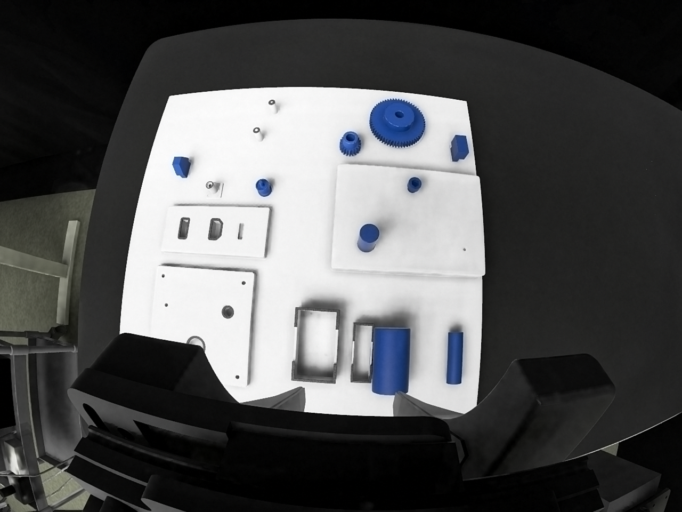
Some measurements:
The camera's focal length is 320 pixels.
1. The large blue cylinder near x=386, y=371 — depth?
25.9 cm.
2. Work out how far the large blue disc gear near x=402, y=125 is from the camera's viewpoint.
31.7 cm.
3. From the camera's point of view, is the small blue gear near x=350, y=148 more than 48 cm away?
No.
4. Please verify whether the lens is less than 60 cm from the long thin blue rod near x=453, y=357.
Yes.
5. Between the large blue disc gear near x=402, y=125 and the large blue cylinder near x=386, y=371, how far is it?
24.2 cm.
